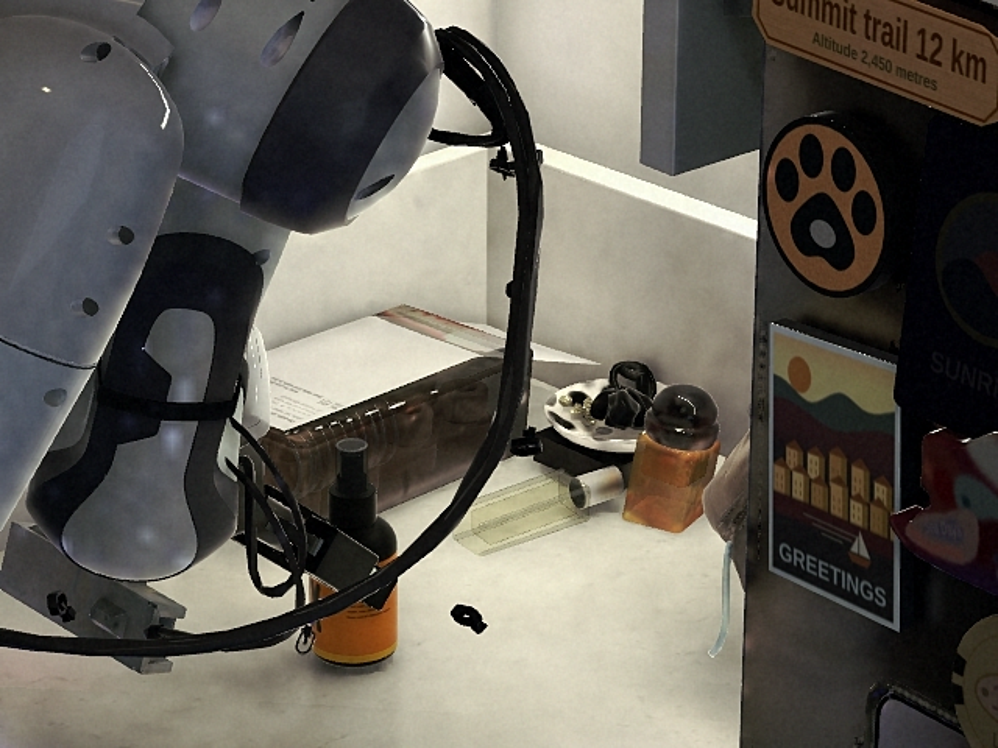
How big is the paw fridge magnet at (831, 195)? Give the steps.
Real span ≈ 5.9 cm
Edges: (805, 116), (864, 292)
Apparent span = sqrt((864 - 805)^2 + (292 - 116)^2) = 186 px
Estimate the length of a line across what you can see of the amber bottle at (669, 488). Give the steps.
Real span ≈ 5.1 cm
Edges: (662, 529), (677, 450)
Apparent span = sqrt((677 - 662)^2 + (529 - 450)^2) = 80 px
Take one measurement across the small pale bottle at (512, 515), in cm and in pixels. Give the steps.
Real span ≈ 8.8 cm
Edges: (453, 536), (589, 489)
Apparent span = sqrt((589 - 453)^2 + (536 - 489)^2) = 144 px
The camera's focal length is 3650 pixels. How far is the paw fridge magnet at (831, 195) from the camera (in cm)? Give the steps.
Distance from the camera = focal length * real span / apparent span = 3650 * 5.9 / 186 = 115.8 cm
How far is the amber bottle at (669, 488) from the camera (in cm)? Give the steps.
Distance from the camera = focal length * real span / apparent span = 3650 * 5.1 / 80 = 232.7 cm
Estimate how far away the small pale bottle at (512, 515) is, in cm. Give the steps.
Distance from the camera = focal length * real span / apparent span = 3650 * 8.8 / 144 = 223.1 cm
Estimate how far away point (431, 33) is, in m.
1.400
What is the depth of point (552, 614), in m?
2.093
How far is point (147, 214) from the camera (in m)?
1.326
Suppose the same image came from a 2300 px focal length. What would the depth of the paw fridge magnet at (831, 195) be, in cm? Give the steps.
Distance from the camera = focal length * real span / apparent span = 2300 * 5.9 / 186 = 73.0 cm
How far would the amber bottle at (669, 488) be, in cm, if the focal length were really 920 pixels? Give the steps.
Distance from the camera = focal length * real span / apparent span = 920 * 5.1 / 80 = 58.6 cm
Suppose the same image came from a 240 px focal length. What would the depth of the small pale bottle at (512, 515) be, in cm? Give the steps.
Distance from the camera = focal length * real span / apparent span = 240 * 8.8 / 144 = 14.7 cm
